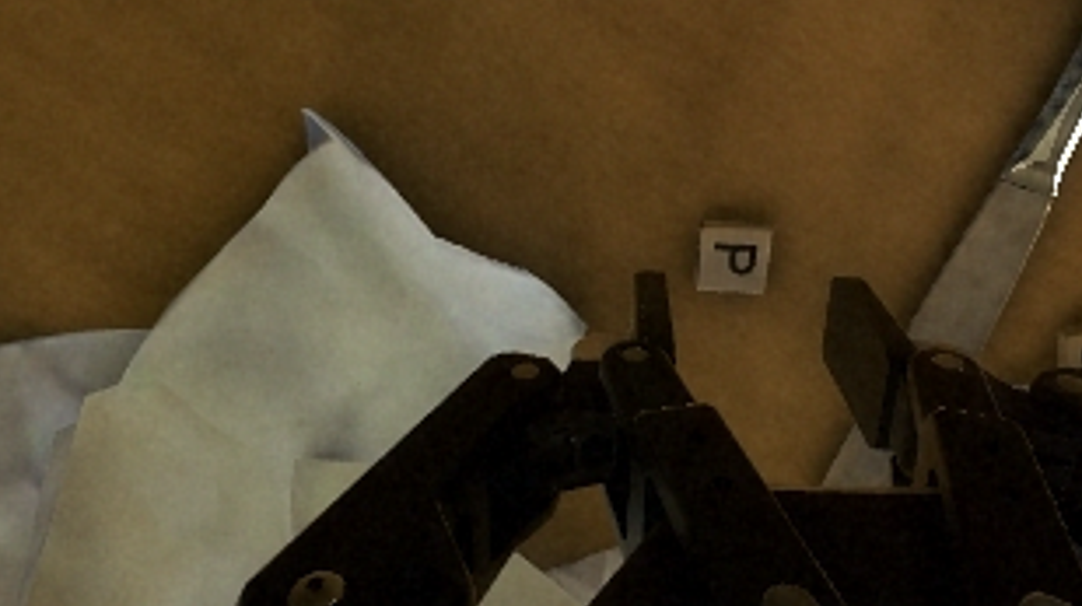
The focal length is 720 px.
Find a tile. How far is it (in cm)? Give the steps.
Pixel: (730, 257)
Edges: (696, 253), (770, 260)
Apparent size = sqrt((770 - 696)**2 + (260 - 253)**2) = 74 px
True size ~ 1.9 cm
Depth = focal length * true size / apparent size = 720 * 1.9 / 74 = 18.5 cm
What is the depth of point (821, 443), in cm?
21.5
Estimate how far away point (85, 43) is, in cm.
17.5
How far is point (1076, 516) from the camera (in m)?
0.12
